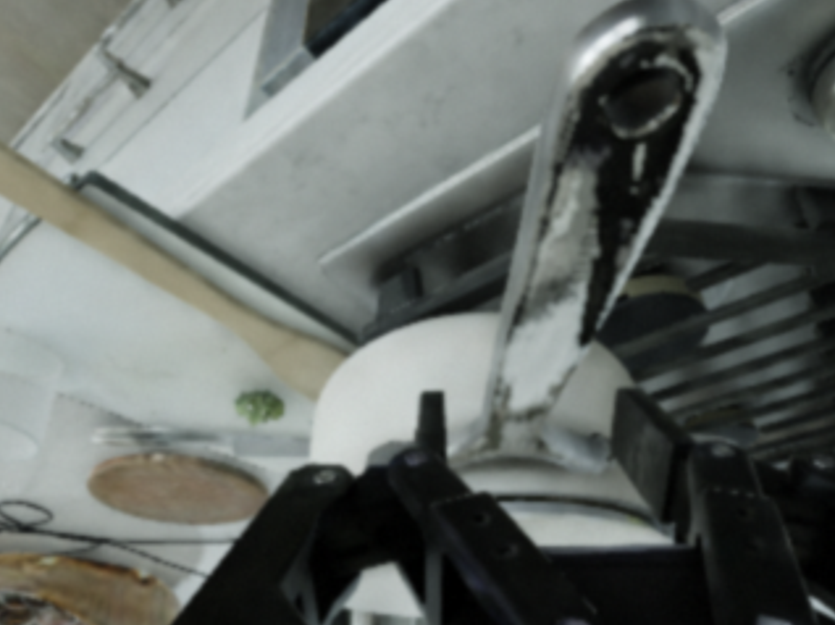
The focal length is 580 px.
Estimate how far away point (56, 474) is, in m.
0.589
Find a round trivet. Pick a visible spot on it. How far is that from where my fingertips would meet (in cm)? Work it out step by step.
Where the fingertips would meet: pixel (529, 413), depth: about 17.4 cm
Round trivet: pixel (179, 497), depth: about 62.5 cm
Forward = object depth - fingertip depth = 62.5 - 17.4 = 45.1 cm
Right of the fingertips: about -29.4 cm
Down from the fingertips: about 11.6 cm
Total distance = sqrt(forward^2 + right^2 + down^2) = sqrt(45.1^2 + (-29.4)^2 + 11.6^2) = 55.1 cm
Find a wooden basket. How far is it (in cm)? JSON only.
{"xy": [77, 586], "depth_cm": 78.1}
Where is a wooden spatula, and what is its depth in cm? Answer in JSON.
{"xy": [319, 363], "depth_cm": 40.8}
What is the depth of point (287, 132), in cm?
27.4
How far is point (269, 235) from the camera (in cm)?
32.7
